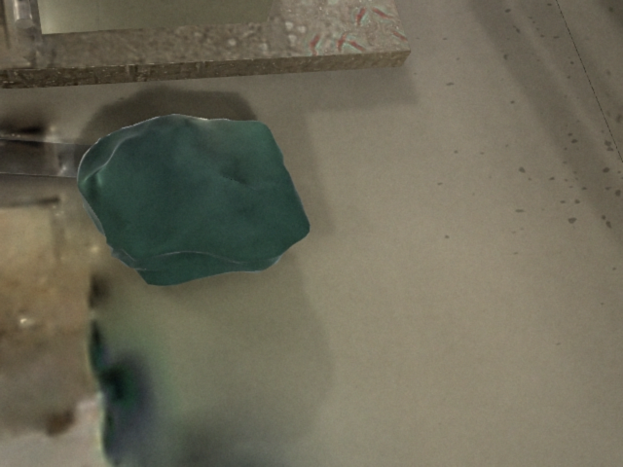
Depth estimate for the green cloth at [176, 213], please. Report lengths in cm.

Around 43.6 cm

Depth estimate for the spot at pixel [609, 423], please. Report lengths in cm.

Around 54.8 cm

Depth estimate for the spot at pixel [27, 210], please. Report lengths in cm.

Around 48.4 cm

